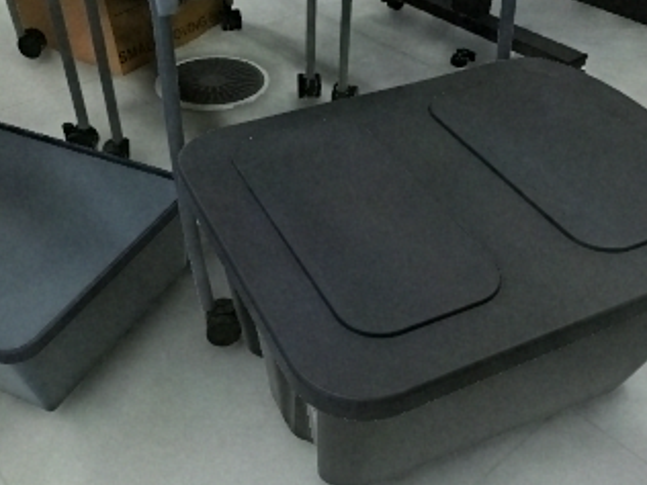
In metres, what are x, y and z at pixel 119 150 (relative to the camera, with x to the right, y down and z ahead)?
(-0.367, -0.158, 1.175)

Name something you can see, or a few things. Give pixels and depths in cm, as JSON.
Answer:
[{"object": "lidded storage box", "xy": [377, 277], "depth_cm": 56.1}, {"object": "flat box", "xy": [44, 265], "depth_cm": 79.5}]

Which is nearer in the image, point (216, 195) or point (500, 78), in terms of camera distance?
point (216, 195)

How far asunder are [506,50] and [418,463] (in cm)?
58.1

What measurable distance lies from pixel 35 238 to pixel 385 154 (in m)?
0.469

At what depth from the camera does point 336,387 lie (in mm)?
472

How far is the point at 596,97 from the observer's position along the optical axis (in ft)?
2.739

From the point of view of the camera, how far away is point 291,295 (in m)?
0.547

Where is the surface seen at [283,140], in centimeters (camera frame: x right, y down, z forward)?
(-4.5, -10.9, 73.3)

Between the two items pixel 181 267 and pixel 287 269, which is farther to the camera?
pixel 181 267

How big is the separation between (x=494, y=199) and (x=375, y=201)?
0.125 m

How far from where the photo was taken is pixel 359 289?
54.8cm

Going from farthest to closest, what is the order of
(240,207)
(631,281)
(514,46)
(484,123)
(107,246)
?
1. (514,46)
2. (107,246)
3. (484,123)
4. (240,207)
5. (631,281)

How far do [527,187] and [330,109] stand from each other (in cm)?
25.8

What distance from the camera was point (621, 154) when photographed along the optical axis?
2.387ft

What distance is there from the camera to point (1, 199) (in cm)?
89.9

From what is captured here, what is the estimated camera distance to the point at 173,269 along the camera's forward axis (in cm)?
96.5

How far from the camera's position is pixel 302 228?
0.612 m
